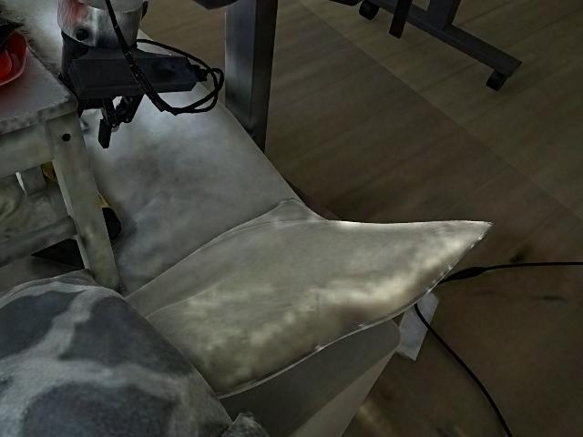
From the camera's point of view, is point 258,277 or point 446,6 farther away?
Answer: point 446,6
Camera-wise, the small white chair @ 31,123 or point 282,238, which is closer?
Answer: small white chair @ 31,123
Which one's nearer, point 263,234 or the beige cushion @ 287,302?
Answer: beige cushion @ 287,302
